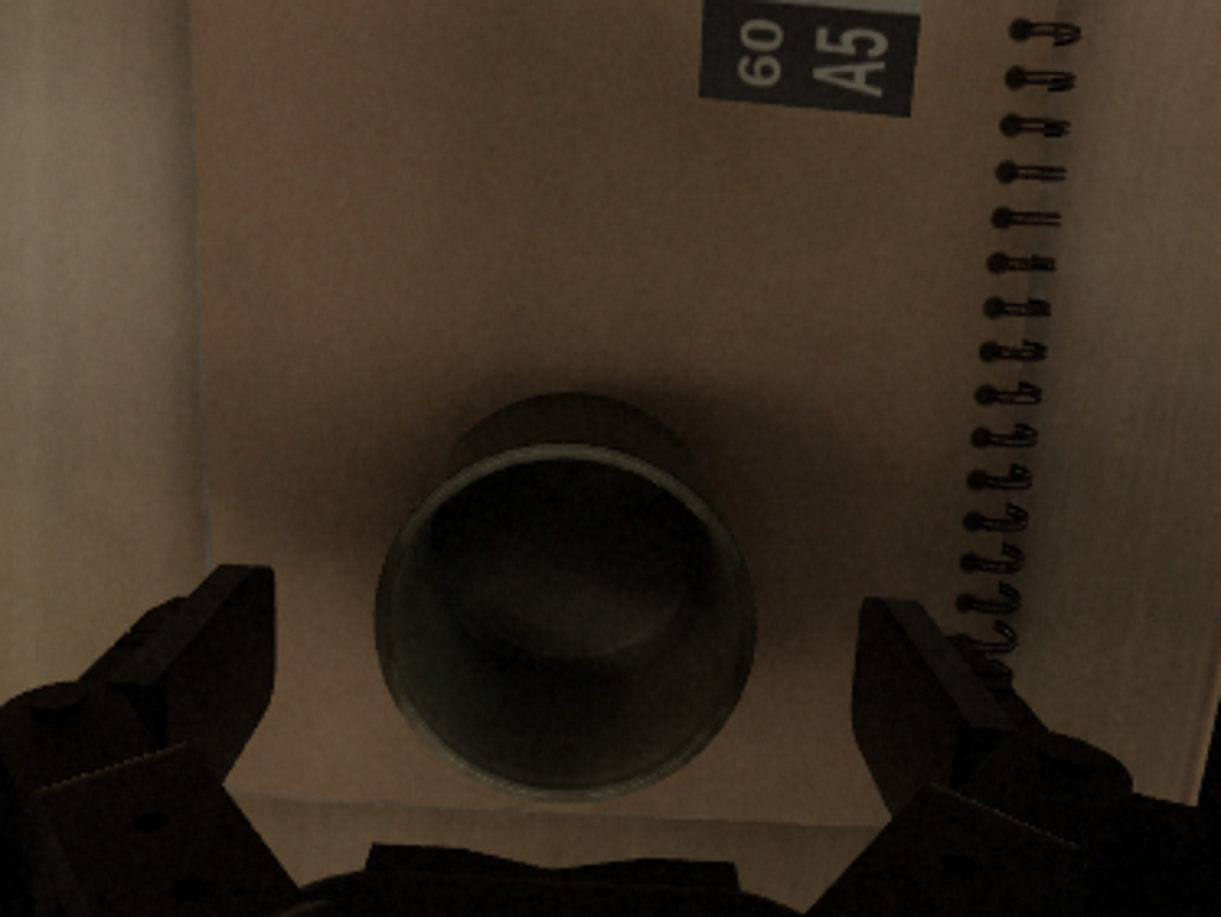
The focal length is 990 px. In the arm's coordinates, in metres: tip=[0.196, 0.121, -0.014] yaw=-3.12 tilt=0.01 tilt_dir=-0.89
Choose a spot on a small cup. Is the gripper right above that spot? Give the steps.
Small cup: pixel (572, 559)
Where the gripper would land: (571, 553)
Error right in the picture ≈ 0.000 m
Error up in the picture ≈ -0.001 m
Picture right, in the arm's axes = (cos(yaw), sin(yaw)) = (cos(-3.12), sin(-3.12)) = (-1.000, -0.022)
Picture up, in the arm's axes = (-sin(yaw), cos(yaw)) = (0.022, -1.000)
Move = error right · picture right + error up · picture up = 0.000 · (-1.000, -0.022) + (-0.001) · (0.022, -1.000) = (0.000, 0.001) m
Target = tip + move = (0.196, 0.121) + (0.000, 0.001) = (0.196, 0.122) m
Distance to move = √(0.000² + 0.001²) = 0.001 m
Lined up (within 0.02 m)? 0.001 < 0.02, so yes
